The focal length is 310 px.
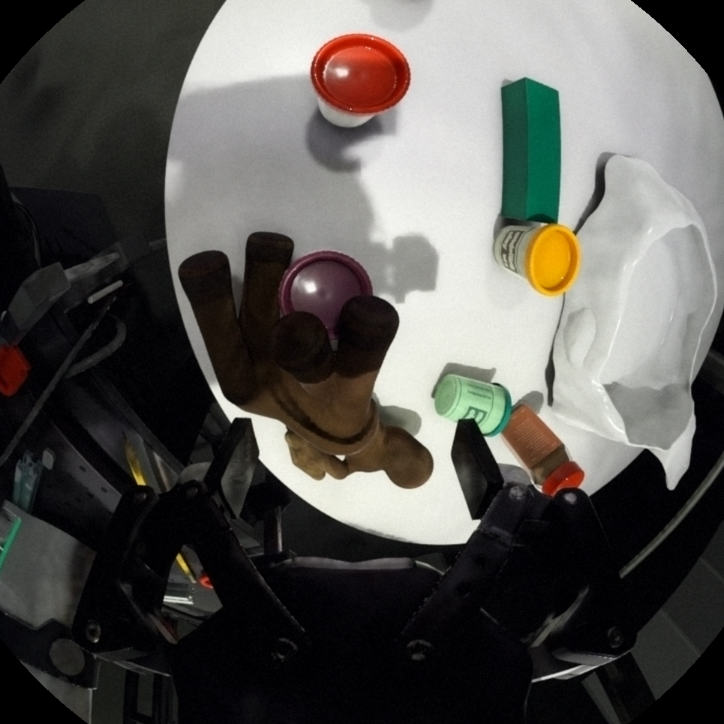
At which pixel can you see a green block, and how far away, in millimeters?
(539, 187), 171 millimeters

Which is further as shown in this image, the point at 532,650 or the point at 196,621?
the point at 196,621

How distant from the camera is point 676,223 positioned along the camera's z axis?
15.4cm

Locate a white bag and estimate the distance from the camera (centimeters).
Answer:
[668, 274], 26.3 centimeters

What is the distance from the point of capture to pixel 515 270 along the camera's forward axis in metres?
0.201

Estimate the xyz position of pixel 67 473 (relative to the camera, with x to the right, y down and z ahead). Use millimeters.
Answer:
(-233, 89, 157)

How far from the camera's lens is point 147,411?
0.976 feet

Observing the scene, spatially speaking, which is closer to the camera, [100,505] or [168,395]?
[100,505]

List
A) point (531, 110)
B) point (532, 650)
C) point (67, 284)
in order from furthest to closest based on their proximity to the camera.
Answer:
1. point (531, 110)
2. point (67, 284)
3. point (532, 650)

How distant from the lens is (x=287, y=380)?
0.188m

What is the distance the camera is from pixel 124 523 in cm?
6.5

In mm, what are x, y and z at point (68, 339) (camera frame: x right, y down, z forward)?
(-190, -14, 138)

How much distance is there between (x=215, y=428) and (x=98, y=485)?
3.335ft

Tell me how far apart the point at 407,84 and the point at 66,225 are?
0.857 meters

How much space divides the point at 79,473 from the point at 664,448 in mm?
570

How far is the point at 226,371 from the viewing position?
0.579ft

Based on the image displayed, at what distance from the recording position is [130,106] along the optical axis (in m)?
0.519

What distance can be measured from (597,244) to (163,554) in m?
0.345

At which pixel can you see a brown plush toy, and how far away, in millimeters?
(286, 352), 138 millimeters

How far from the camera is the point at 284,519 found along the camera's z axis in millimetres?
1439
